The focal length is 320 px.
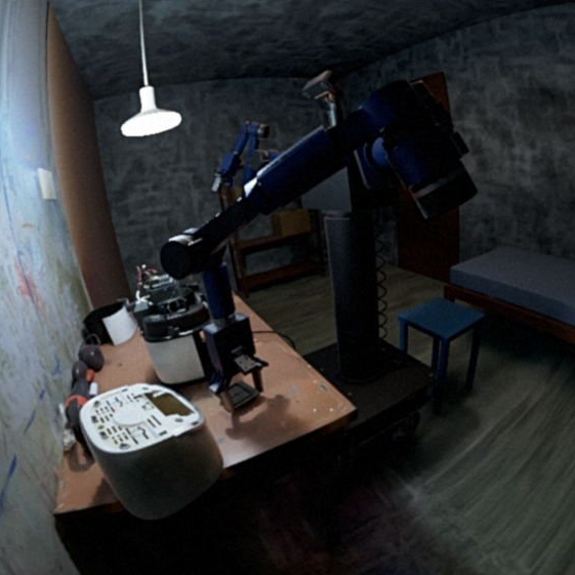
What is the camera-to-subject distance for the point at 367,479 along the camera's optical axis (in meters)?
1.077

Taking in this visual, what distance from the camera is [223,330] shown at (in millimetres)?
552

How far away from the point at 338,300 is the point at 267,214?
67.3 centimetres

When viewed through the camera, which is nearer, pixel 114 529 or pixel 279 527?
pixel 114 529

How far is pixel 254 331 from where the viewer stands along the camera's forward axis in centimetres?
95.7

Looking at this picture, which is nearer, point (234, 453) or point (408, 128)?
point (408, 128)

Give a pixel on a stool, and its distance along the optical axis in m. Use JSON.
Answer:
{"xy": [449, 322], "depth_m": 1.284}

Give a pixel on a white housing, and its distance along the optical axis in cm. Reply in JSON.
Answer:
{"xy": [161, 482], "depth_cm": 37.3}

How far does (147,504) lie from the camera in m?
0.364

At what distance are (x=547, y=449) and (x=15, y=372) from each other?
5.960 feet

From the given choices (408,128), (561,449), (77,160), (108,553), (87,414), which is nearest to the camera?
(408,128)

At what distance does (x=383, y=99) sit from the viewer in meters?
0.292

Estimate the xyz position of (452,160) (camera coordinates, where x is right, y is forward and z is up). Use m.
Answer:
(0.175, 0.289, 0.136)

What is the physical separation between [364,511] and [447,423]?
59.4 cm

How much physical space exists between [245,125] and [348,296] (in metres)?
0.857

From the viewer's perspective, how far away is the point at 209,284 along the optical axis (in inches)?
20.75

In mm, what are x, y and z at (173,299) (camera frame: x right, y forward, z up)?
(-264, 706, -28)

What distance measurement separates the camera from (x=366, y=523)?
2.907 ft

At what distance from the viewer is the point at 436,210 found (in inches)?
12.47
